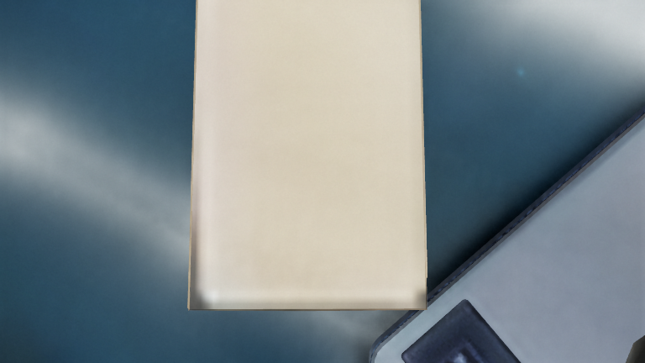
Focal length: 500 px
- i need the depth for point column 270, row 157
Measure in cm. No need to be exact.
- 13 cm.
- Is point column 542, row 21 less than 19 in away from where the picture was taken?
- Yes.
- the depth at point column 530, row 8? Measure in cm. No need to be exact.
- 26 cm.
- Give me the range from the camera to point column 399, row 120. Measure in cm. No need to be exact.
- 13 cm.
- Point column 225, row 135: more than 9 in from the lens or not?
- No.
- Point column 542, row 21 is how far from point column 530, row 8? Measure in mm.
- 9 mm.
